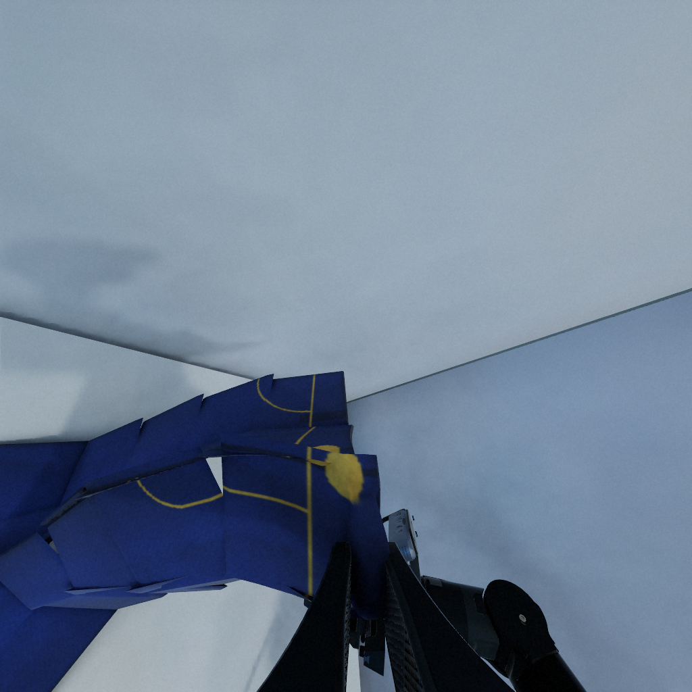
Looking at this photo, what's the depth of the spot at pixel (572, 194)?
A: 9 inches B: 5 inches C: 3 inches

A: 9 inches

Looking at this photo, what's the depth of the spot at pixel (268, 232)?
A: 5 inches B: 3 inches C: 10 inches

C: 10 inches

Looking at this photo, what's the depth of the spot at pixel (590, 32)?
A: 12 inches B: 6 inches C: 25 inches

B: 6 inches

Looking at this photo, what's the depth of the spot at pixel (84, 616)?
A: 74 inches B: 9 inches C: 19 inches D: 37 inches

B: 9 inches

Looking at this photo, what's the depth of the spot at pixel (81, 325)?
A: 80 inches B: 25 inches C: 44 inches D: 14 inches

D: 14 inches

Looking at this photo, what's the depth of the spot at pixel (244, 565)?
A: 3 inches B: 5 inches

B: 5 inches

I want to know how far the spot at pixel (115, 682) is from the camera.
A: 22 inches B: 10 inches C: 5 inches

B: 10 inches

